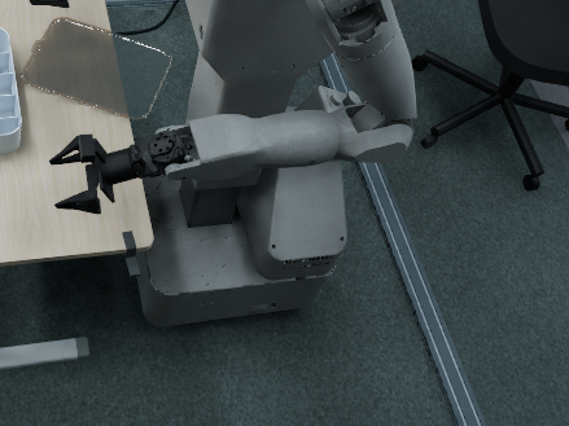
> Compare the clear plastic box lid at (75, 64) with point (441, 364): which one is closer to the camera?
the clear plastic box lid at (75, 64)
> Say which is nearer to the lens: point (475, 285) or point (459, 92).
point (475, 285)
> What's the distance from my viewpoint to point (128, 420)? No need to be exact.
6 ft
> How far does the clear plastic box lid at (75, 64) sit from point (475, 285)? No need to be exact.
5 ft
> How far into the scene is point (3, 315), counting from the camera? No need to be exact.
7 ft
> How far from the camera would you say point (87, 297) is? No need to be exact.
7 ft
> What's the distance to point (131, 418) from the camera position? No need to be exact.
6 ft
